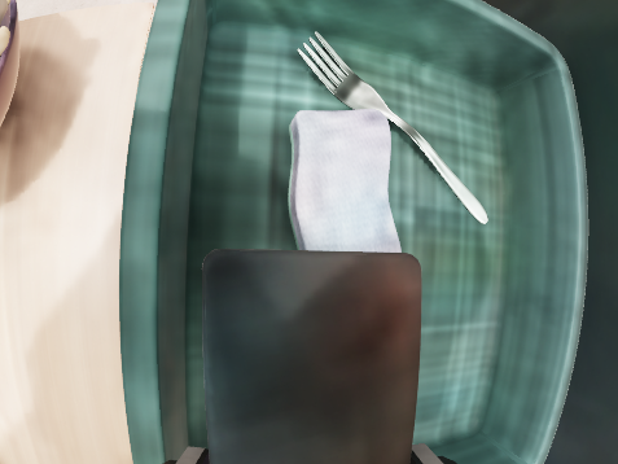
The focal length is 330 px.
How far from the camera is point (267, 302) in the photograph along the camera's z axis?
0.219ft

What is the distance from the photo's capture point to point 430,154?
0.216m

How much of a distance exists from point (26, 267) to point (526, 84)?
38.6 centimetres

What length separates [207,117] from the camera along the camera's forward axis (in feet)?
0.619

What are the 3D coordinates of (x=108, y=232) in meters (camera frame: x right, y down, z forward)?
(-0.121, -0.001, 0.176)

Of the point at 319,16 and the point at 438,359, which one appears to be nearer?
the point at 319,16

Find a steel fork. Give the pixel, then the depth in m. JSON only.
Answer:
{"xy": [351, 86], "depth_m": 0.210}

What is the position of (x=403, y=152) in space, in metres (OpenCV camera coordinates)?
(0.066, -0.056, 0.221)

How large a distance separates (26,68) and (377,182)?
0.852ft

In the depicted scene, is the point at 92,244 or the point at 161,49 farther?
the point at 92,244

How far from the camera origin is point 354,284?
0.239ft

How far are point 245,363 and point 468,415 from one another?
264 mm

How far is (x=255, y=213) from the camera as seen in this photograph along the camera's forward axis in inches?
7.68

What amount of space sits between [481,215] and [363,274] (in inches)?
7.99

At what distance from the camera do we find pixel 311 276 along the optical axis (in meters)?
0.070

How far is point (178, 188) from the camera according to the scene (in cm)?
14.3

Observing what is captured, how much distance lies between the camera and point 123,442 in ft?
0.559

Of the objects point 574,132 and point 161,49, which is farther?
point 574,132
